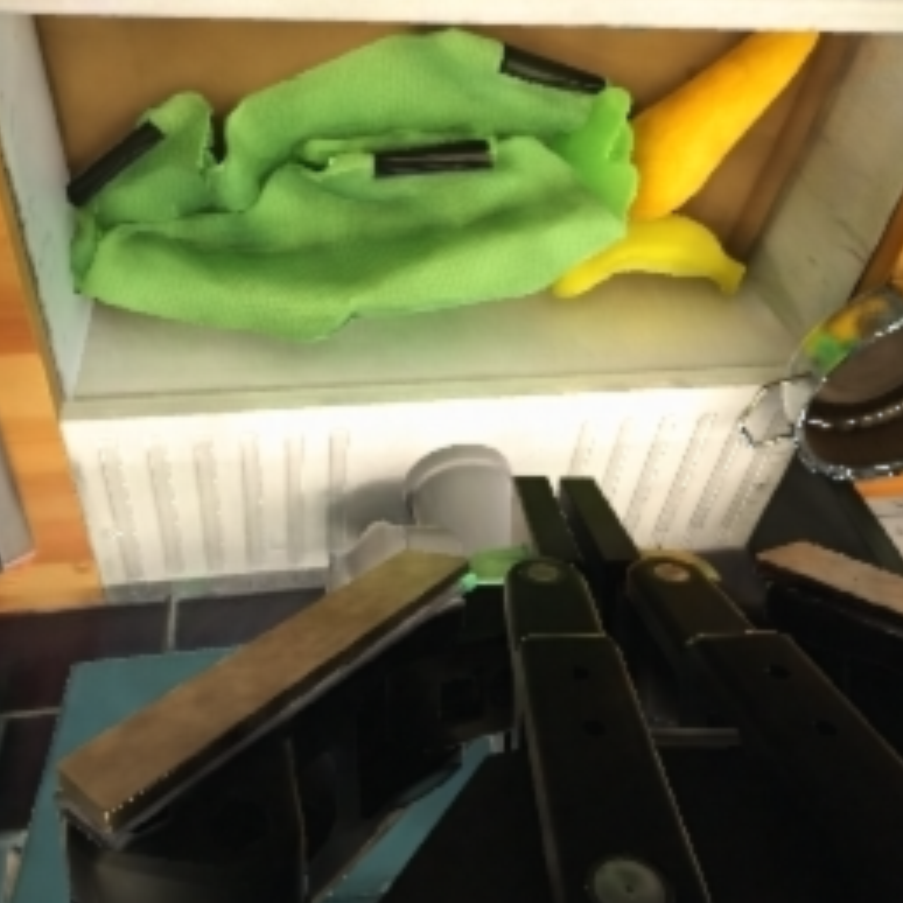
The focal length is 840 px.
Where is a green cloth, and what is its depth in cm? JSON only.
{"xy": [460, 187], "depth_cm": 35.1}
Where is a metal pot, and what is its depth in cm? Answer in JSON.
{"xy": [848, 425], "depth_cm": 38.2}
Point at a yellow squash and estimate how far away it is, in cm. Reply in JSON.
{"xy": [666, 152], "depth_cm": 33.8}
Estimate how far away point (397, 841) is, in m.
0.283
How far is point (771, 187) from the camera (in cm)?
39.9
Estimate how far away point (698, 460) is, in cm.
39.0
